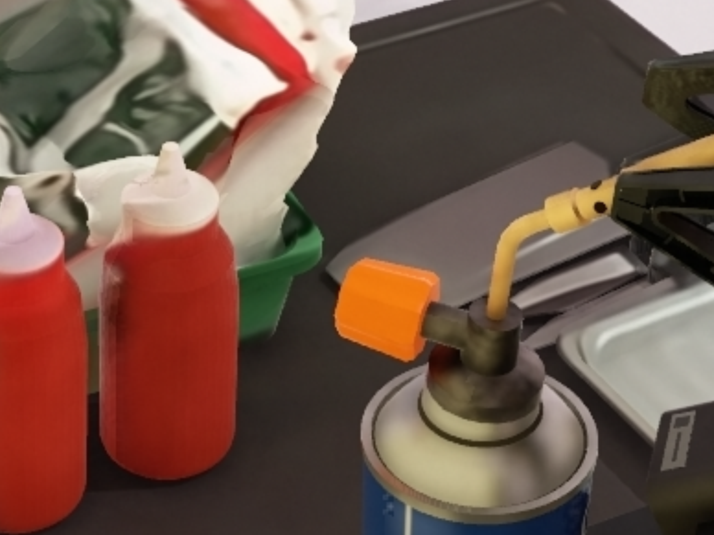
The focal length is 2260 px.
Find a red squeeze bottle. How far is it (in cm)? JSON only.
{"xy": [195, 324], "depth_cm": 85.8}
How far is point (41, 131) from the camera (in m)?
0.96
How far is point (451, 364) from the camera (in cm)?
63.0
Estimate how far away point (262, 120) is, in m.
0.94
